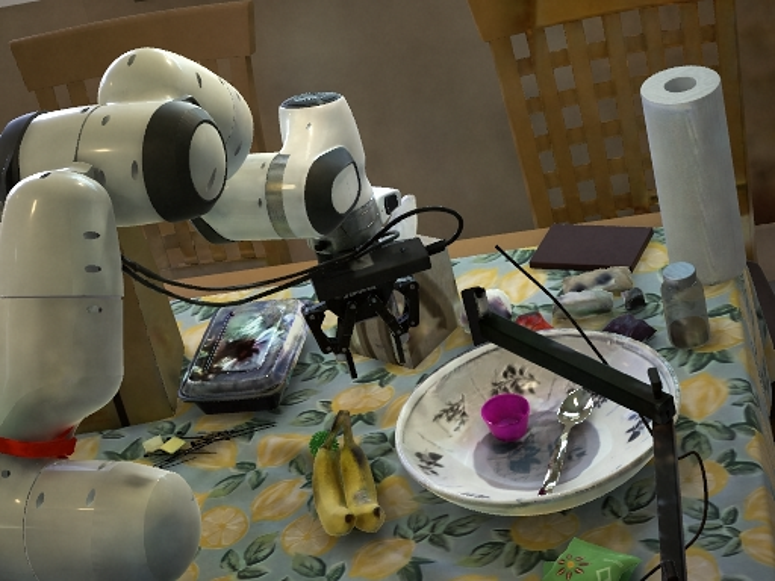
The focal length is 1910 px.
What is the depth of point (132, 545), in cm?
155.6
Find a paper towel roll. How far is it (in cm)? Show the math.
Location: (675, 141)
Edge pixels: (677, 66), (713, 285)
Apparent size = √((713 − 677)² + (285 − 66)²) = 222 px
True size ≈ 29.3 cm
Distance = focal length × true size / apparent size = 1910 × 29.3 / 222 = 252.1 cm
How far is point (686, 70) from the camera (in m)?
2.430
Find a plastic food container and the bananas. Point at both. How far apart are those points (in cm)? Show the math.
Plastic food container: at (248, 406), depth ≈ 247.1 cm
Bananas: at (359, 486), depth ≈ 225.8 cm
Gap across the image ≈ 16.8 cm
Depth gap = 247.1 − 225.8 = 21.3 cm
Distance = √(gap across the image² + depth gap²) = √(16.8² + 21.3²) = 27.1 cm
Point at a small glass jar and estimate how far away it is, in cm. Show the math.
Location: (680, 312)
Edge pixels: (664, 317), (706, 310)
Apparent size = √((706 − 664)² + (317 − 310)²) = 43 px
True size ≈ 5.2 cm
Distance = focal length × true size / apparent size = 1910 × 5.2 / 43 = 231.0 cm
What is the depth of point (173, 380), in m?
2.581
